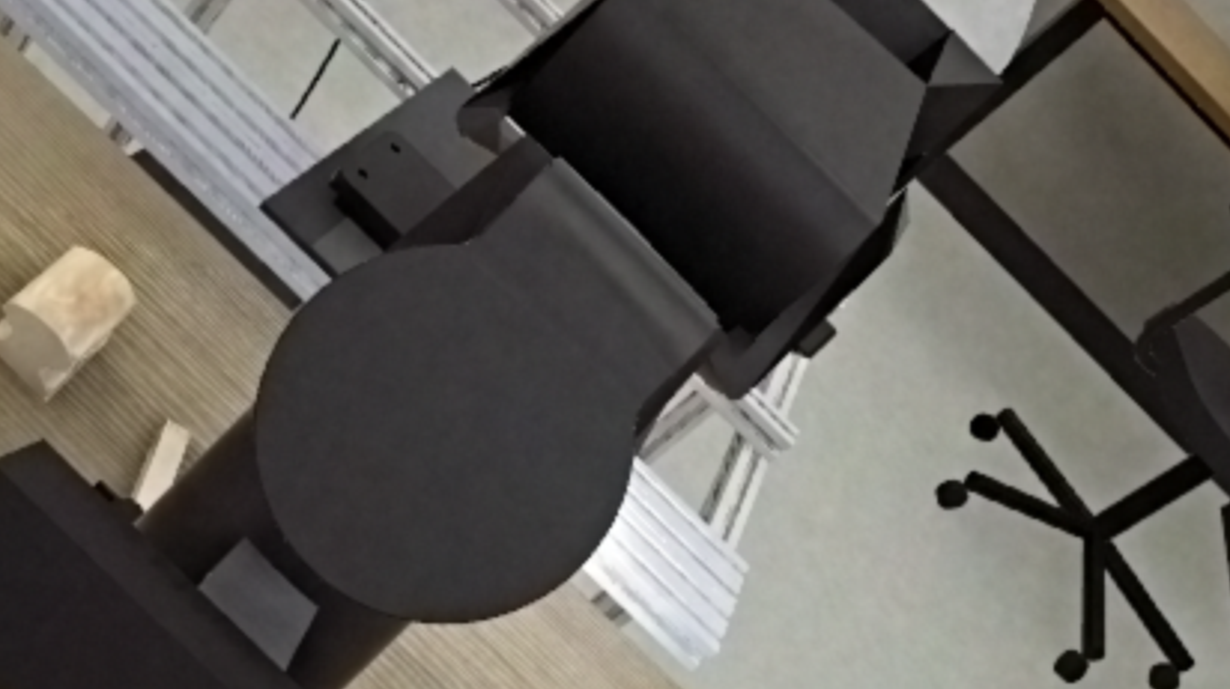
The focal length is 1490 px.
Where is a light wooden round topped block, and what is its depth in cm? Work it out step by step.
Pixel: (100, 299)
Edge pixels: (11, 366), (113, 265)
Size in the image = √((113 − 11)² + (366 − 265)²) = 144 px
Actual size ≈ 5.3 cm
Depth = focal length × actual size ÷ size in the image = 1490 × 5.3 ÷ 144 = 54.8 cm
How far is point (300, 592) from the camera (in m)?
0.290
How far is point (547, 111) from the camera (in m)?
0.289
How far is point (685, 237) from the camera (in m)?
0.289
